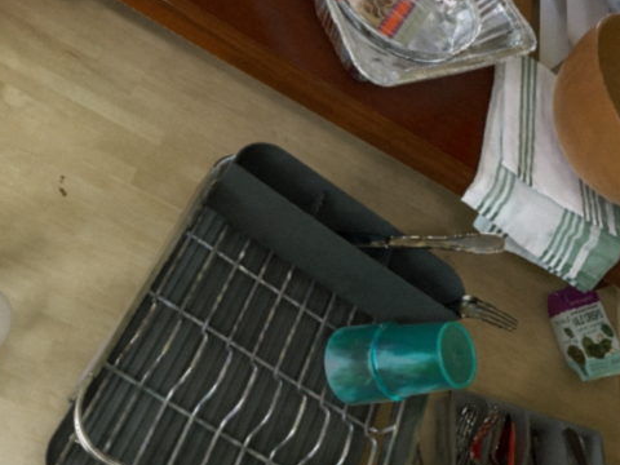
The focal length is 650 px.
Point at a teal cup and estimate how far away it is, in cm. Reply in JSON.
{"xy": [392, 371], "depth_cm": 65.7}
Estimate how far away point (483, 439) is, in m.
0.80
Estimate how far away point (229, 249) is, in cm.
75.9
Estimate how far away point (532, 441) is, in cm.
88.9
